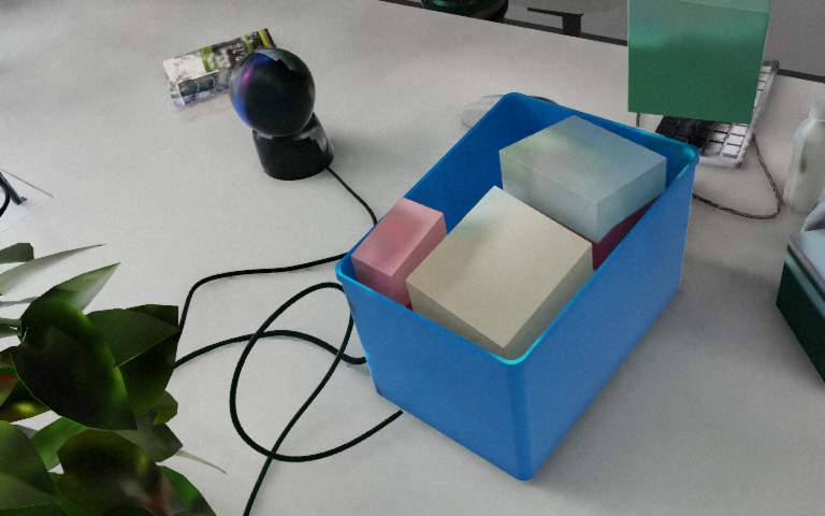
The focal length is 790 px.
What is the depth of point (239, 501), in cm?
61.1
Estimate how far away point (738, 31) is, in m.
0.39
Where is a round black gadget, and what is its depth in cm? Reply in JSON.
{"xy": [260, 94], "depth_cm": 83.4}
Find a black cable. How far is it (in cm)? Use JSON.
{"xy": [316, 262], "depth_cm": 78.9}
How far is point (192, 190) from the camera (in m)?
0.93
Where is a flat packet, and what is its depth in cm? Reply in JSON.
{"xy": [191, 112], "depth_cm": 106.0}
